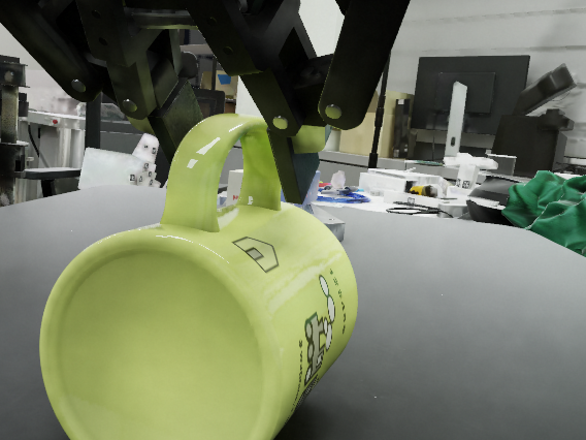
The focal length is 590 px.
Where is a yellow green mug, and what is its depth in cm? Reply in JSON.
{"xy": [142, 320], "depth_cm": 18.1}
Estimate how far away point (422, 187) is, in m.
1.34
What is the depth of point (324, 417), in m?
0.25
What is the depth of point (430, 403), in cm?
27.4
